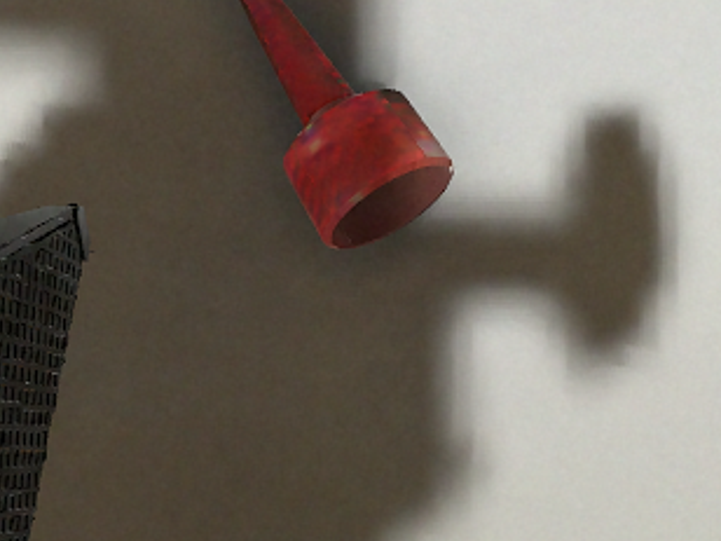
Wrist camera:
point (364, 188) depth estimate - 190mm
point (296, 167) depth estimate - 198mm
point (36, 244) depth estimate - 94mm
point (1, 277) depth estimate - 86mm
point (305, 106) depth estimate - 203mm
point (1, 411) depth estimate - 87mm
